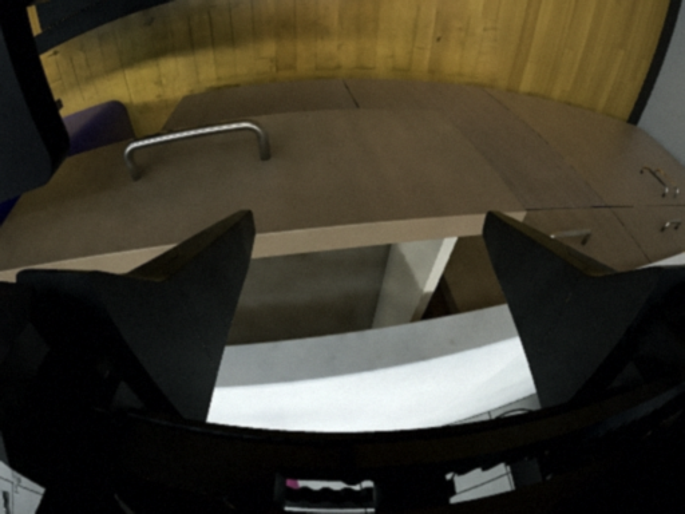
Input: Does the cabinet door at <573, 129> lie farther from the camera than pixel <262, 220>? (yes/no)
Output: Yes.
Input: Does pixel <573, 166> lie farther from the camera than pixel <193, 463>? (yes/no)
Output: Yes.
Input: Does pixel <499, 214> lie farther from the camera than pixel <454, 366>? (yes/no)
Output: No.
